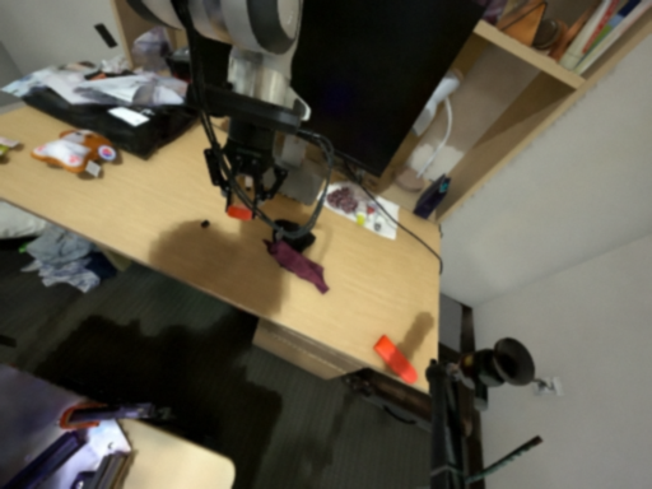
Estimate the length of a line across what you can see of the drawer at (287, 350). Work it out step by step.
Real span ≈ 37.5 cm
Opposite edges: (254, 334), (337, 375)
Span in pixels = √((337 − 254)² + (375 − 334)²) = 93 px
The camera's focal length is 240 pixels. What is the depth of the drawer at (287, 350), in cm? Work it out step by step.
Distance = focal length × real span / span in pixels = 240 × 37.5 / 93 = 96.8 cm
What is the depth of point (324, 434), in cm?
106.0
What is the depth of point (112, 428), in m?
0.35
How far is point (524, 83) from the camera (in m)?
0.71
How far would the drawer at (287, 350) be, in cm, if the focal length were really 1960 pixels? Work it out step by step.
Distance = focal length × real span / span in pixels = 1960 × 37.5 / 93 = 790.3 cm
